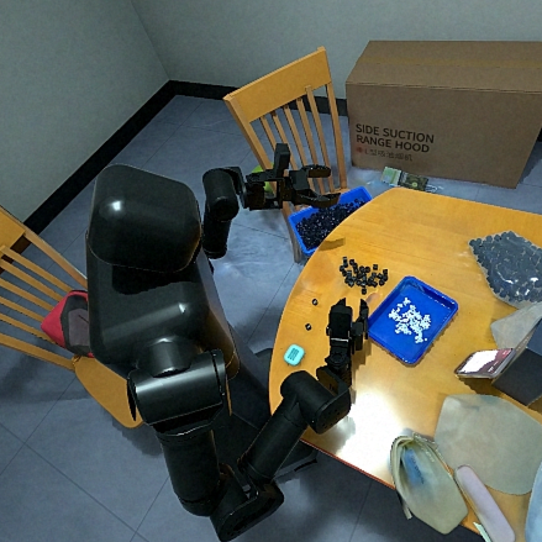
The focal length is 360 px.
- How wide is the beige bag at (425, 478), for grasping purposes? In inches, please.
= 4.6
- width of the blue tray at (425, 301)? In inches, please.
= 6.4
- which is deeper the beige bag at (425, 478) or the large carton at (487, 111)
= large carton
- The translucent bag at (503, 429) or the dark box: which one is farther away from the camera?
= translucent bag
